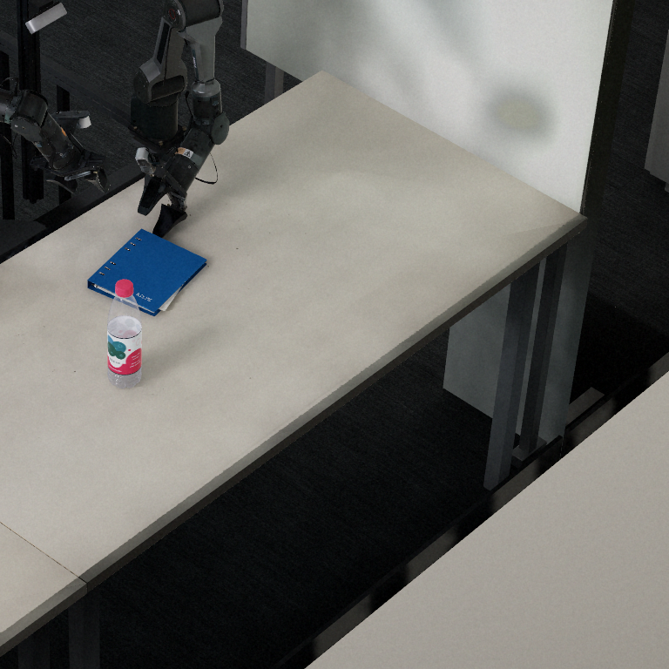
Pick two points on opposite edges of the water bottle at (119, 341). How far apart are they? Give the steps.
Real size ≈ 6.2 cm
Edge pixels: (107, 341), (141, 341)
Apparent size = 141 - 107 = 34 px
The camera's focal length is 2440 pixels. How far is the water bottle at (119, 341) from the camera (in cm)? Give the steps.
Depth = focal length * real size / apparent size = 2440 * 6.2 / 34 = 444.9 cm
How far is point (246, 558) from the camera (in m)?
5.188
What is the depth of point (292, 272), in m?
4.740
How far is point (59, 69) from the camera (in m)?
5.181
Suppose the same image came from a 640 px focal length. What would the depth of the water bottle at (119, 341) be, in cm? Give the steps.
Depth = focal length * real size / apparent size = 640 * 6.2 / 34 = 116.7 cm
